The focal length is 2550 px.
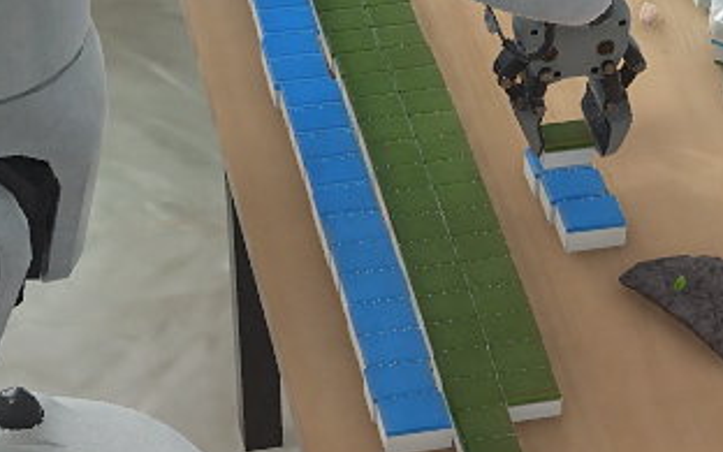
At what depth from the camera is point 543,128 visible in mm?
1774

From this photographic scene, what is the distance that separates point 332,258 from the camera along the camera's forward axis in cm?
173.4

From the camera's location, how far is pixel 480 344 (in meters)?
1.662

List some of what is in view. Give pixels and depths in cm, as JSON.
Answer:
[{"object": "blue row tile", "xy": [378, 286], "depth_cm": 170.3}]

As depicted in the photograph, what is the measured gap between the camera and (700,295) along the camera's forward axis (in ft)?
5.548

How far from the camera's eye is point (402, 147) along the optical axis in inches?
71.95

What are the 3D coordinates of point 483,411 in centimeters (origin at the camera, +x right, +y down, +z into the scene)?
(7.7, 11.7, 161.1)

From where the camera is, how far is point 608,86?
5.648ft

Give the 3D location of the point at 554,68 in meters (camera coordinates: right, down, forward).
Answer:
(0.129, -0.105, 1.707)

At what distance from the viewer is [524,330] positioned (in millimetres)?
1672

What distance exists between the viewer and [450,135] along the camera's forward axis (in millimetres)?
1838

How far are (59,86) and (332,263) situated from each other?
23.1 centimetres
